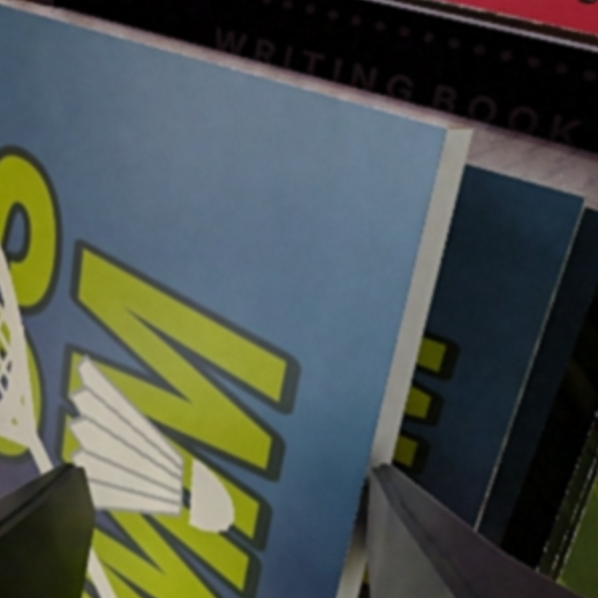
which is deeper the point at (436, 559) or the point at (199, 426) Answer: The point at (199, 426).
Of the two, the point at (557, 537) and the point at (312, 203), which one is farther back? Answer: The point at (557, 537).
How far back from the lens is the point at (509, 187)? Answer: ~15.5 cm.
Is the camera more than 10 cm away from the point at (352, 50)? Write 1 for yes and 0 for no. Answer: 1
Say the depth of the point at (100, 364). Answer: ~14.2 cm.
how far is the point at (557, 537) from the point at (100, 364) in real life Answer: ~9.1 cm.
